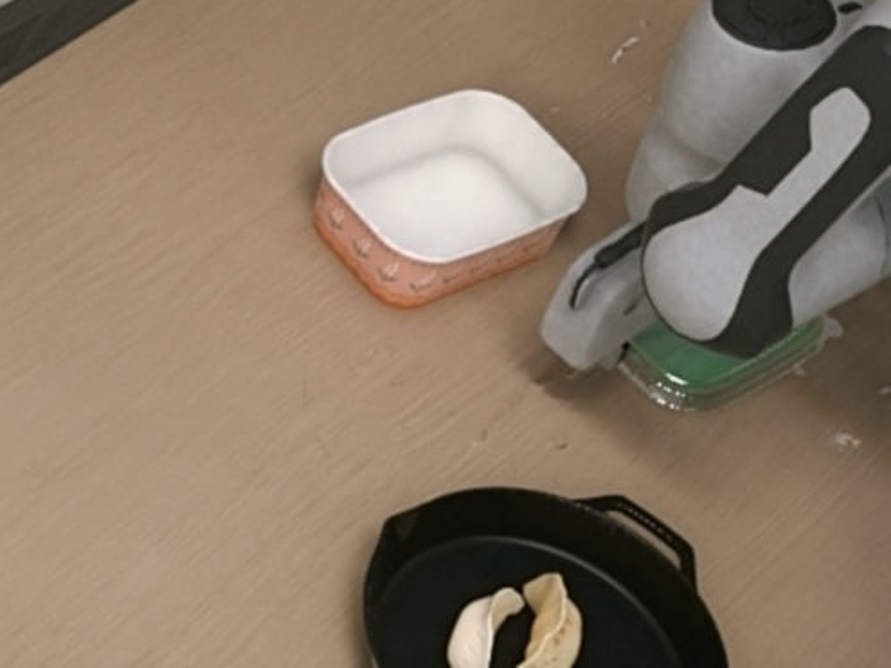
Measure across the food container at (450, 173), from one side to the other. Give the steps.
Real size ≈ 12.2 cm
Opposite edges: (410, 106), (481, 282)
Size in the image = √((481 − 410)² + (282 − 106)²) = 190 px
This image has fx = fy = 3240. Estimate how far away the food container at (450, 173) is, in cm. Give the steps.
Depth = focal length × real size / size in the image = 3240 × 12.2 / 190 = 208.0 cm
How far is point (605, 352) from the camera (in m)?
1.929
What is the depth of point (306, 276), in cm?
200.6
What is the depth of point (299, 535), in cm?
185.4
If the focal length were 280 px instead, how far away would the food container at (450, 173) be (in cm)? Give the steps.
Depth = focal length × real size / size in the image = 280 × 12.2 / 190 = 18.0 cm
